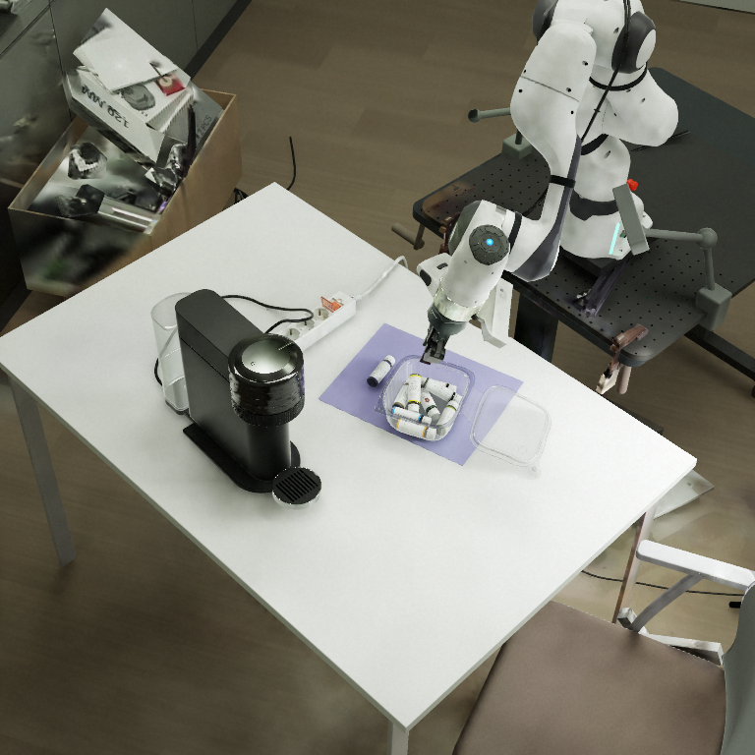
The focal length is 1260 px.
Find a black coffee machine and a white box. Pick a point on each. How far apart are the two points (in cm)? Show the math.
Black coffee machine: pixel (248, 367), depth ≈ 210.9 cm
White box: pixel (107, 56), depth ≈ 349.1 cm
Gap across the image ≈ 102.3 cm
Depth gap = 349.1 − 210.9 = 138.2 cm
Straight-line distance = √(gap across the image² + depth gap²) = √(102.3² + 138.2²) = 171.9 cm
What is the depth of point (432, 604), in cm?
215.9
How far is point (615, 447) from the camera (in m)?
2.416
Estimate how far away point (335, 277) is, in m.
2.746
